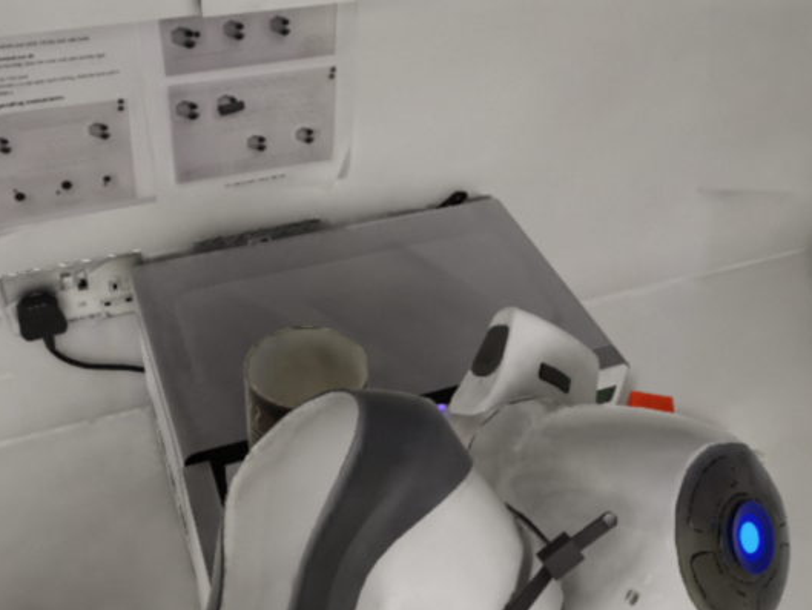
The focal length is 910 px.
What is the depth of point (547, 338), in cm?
48.0
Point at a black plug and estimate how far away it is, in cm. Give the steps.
Pixel: (36, 324)
Endpoints: (18, 327), (65, 317)
Apparent span = sqrt((65 - 18)^2 + (327 - 317)^2) = 48 px
Physical span: about 4.8 cm
Distance from the camera = focal length * physical span / apparent span = 910 * 4.8 / 48 = 91.0 cm
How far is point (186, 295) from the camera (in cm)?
91.5
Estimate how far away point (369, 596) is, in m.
0.28
